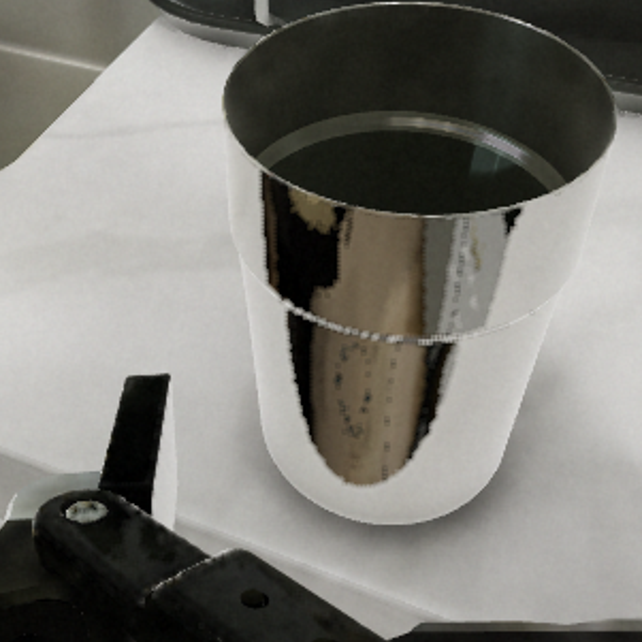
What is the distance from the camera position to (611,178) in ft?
1.061

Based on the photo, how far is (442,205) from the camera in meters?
0.234

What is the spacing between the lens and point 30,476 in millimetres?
245

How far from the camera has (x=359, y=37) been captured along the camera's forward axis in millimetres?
207

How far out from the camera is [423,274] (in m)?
0.164

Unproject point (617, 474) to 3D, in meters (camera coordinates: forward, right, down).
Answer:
(0.244, 0.068, 0.035)

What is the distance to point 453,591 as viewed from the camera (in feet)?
0.724

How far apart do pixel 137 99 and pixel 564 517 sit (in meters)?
0.208

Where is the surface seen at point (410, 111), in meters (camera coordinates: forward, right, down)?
(0.221, 0.019, -0.046)

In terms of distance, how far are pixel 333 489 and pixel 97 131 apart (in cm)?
17.5

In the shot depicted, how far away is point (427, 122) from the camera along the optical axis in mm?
222

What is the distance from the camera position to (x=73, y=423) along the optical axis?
248 millimetres

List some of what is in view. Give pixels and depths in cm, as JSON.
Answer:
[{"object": "silver cup", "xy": [387, 220], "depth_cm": 15.6}]
